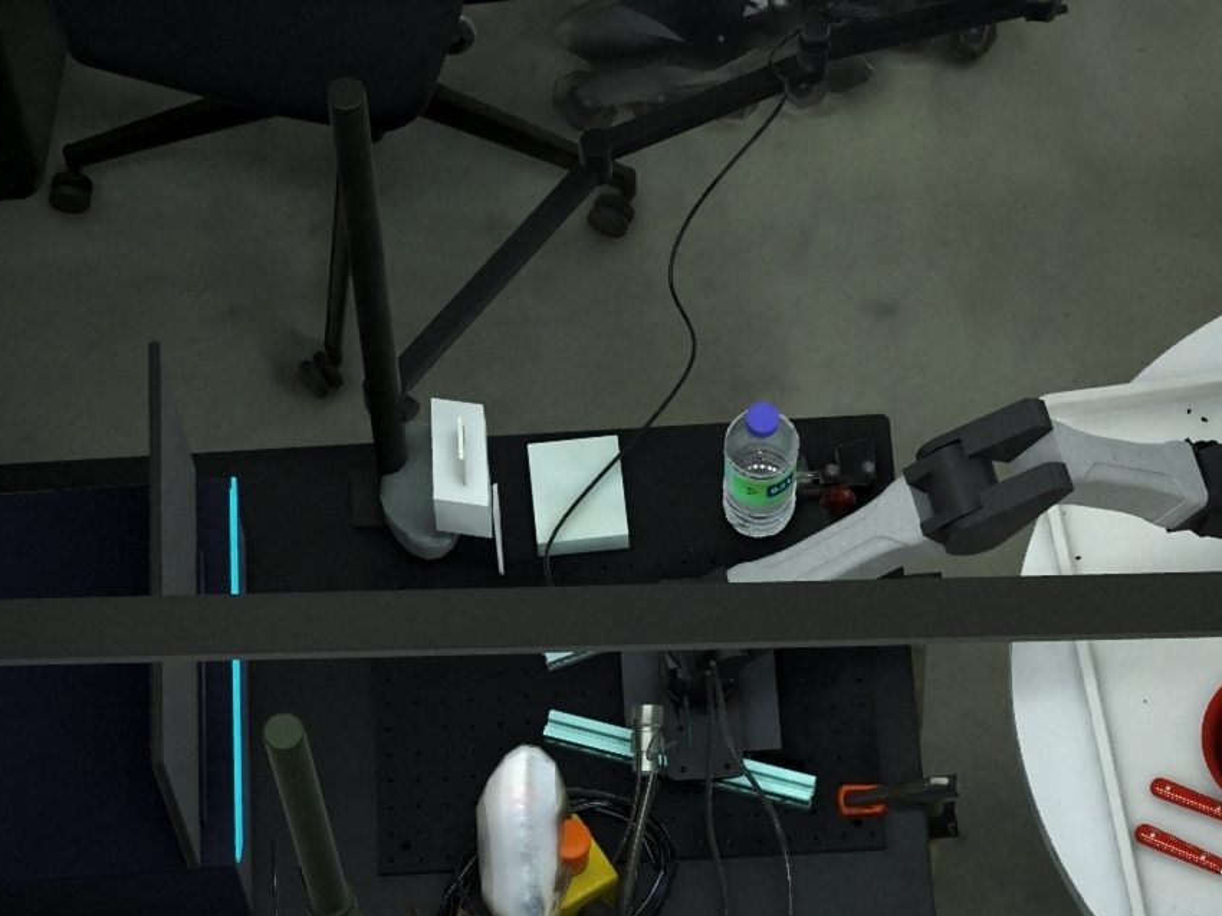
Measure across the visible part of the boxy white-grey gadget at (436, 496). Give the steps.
Actual size ≈ 14.8 cm
Opposite edges: (436, 398), (436, 557)
Apparent size = 557 − 398 = 159 px
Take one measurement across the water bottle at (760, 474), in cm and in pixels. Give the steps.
Actual size ≈ 6.4 cm
Opposite edges: (724, 472), (794, 476)
Apparent size = √((794 − 724)² + (476 − 472)²) = 70 px
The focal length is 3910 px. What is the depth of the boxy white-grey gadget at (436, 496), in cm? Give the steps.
Depth = focal length × actual size / apparent size = 3910 × 14.8 / 159 = 363.9 cm
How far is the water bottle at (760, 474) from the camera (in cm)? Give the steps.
Depth = focal length × actual size / apparent size = 3910 × 6.4 / 70 = 357.5 cm
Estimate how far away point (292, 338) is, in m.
4.703
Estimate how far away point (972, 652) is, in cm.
450.6
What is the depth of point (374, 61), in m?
4.303
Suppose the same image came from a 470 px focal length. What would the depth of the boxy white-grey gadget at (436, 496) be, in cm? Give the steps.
Depth = focal length × actual size / apparent size = 470 × 14.8 / 159 = 43.7 cm
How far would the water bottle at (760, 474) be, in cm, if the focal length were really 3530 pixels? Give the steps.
Depth = focal length × actual size / apparent size = 3530 × 6.4 / 70 = 322.7 cm
